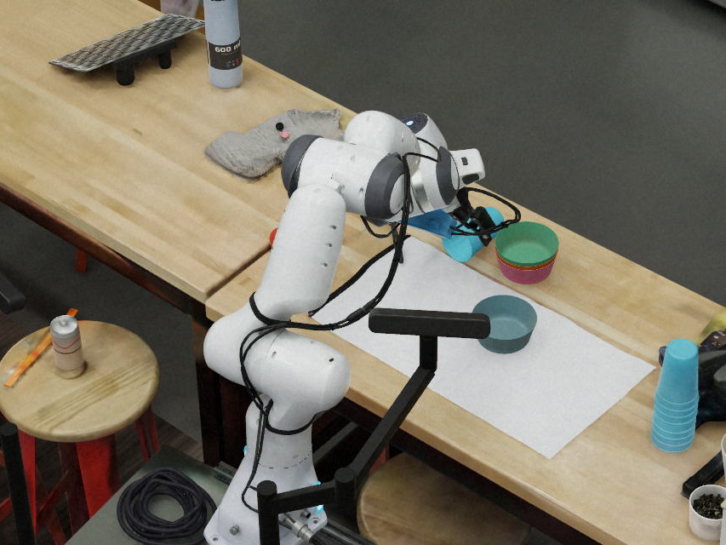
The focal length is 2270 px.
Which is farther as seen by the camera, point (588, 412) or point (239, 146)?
point (239, 146)

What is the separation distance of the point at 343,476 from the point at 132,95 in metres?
1.754

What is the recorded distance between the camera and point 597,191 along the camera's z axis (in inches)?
237.74

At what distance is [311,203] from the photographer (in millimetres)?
3625

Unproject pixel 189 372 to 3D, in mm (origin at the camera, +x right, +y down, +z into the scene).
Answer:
(-425, 245, 5544)

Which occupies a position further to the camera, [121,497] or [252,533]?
[121,497]

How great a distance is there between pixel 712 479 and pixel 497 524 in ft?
1.689

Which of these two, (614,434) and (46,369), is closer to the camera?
(614,434)

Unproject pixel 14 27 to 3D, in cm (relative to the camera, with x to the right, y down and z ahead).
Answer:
(-76.1, -53.3, 493.5)

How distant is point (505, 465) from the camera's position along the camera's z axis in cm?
394.7

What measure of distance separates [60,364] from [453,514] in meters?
0.865

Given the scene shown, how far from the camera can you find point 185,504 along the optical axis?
407.8cm

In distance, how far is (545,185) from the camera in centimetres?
605.7

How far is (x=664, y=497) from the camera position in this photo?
3.886 meters

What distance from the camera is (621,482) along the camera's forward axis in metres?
3.914

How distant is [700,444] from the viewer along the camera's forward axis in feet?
13.058

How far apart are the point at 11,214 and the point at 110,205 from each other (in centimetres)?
155.4
